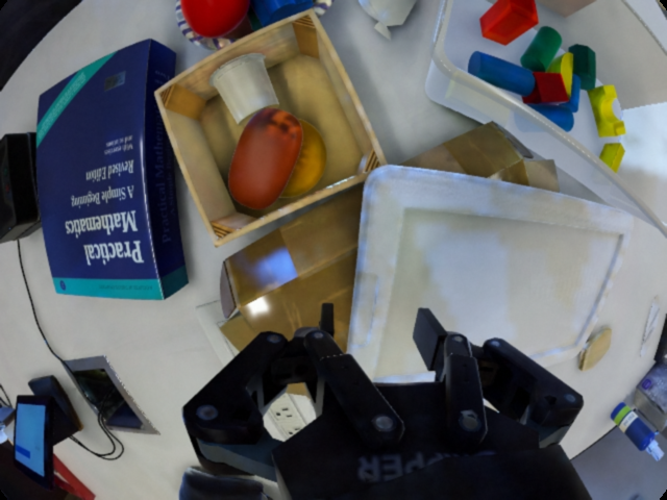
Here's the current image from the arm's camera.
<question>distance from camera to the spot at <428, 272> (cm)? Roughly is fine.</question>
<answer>Approximately 20 centimeters.</answer>
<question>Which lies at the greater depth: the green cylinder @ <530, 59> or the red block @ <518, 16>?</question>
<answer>The green cylinder.</answer>
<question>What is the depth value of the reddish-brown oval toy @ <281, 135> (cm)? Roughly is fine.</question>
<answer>Approximately 19 centimeters.</answer>
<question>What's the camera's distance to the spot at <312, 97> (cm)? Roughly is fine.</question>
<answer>Approximately 22 centimeters.</answer>
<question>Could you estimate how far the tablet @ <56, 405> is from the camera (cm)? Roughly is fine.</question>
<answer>Approximately 31 centimeters.</answer>
